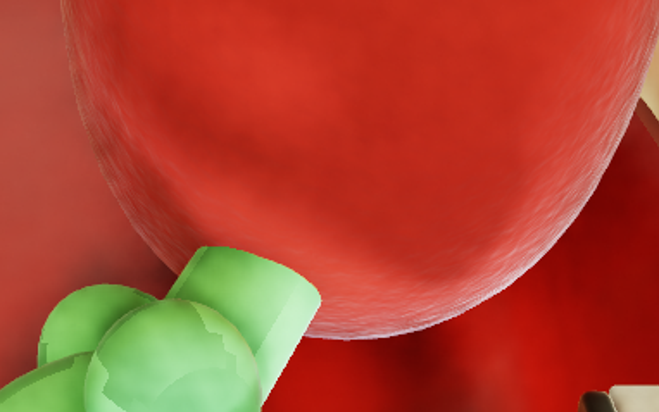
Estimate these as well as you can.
lens-to-spot at pixel (4, 302) distance: 15.7 cm.
lens-to-spot at pixel (56, 161) distance: 17.3 cm.
farther target (the spot at pixel (475, 381), the spot at pixel (54, 362)): The spot at pixel (475, 381).
the spot at pixel (56, 161)–the spot at pixel (54, 362) distance: 7.7 cm.
range to the spot at pixel (247, 404): 9.8 cm.
measured depth of the spot at pixel (245, 299): 10.8 cm.
